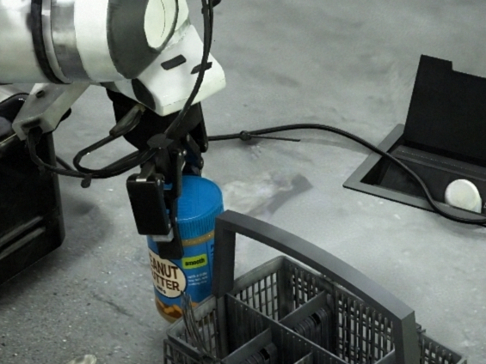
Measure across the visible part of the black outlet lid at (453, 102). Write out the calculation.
Physical span ≈ 8.6 cm
Edge pixels: (443, 149), (461, 72)
Span in the image = √((461 − 443)² + (149 − 72)²) = 79 px
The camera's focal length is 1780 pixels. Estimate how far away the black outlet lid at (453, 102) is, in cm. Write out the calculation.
Depth = focal length × physical span ÷ span in the image = 1780 × 8.6 ÷ 79 = 193.8 cm
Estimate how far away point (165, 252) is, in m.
1.575
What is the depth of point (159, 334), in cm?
171.7
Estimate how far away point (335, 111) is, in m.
2.017
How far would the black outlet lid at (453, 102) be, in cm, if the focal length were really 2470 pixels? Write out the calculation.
Depth = focal length × physical span ÷ span in the image = 2470 × 8.6 ÷ 79 = 268.9 cm
